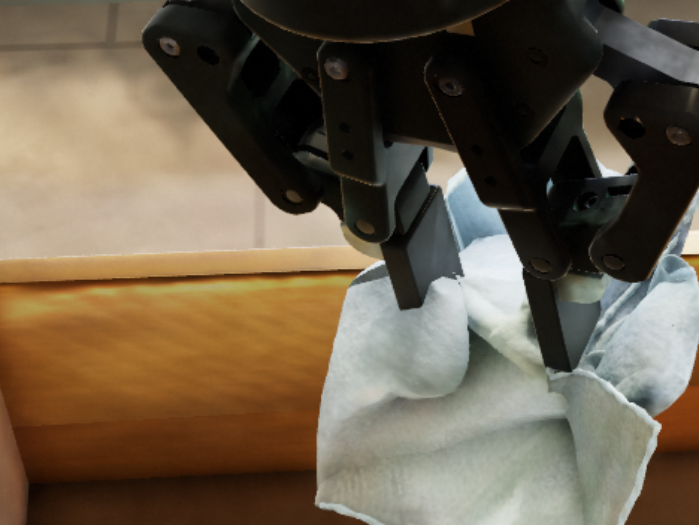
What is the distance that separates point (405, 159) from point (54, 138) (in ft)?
4.334

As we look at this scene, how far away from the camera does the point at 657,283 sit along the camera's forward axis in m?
0.448

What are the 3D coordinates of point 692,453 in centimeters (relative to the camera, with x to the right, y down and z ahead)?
(13.9, 7.8, 74.4)

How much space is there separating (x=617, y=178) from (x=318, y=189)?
0.071 meters

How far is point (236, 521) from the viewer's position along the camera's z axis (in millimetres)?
729

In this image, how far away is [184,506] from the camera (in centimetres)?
73.4

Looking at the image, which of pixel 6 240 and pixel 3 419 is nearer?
pixel 3 419

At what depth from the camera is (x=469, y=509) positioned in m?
0.452

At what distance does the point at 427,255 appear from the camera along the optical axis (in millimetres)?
445

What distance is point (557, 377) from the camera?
1.443ft

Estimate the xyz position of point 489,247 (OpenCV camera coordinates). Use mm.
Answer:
(38, -4, 501)

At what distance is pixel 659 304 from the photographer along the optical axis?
0.440 meters

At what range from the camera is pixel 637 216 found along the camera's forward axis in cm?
38.0

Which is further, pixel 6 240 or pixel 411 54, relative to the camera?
pixel 6 240

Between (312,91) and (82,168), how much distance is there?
50.02 inches

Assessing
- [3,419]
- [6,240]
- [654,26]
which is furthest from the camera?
[6,240]

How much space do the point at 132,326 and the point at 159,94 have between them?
3.609 feet

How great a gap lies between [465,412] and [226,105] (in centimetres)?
9.8

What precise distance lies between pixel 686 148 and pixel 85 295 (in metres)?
0.326

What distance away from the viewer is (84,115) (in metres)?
1.724

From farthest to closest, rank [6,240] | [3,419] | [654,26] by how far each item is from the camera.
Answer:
[6,240], [3,419], [654,26]

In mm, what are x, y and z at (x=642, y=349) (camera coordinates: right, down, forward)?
(70, 21, 434)
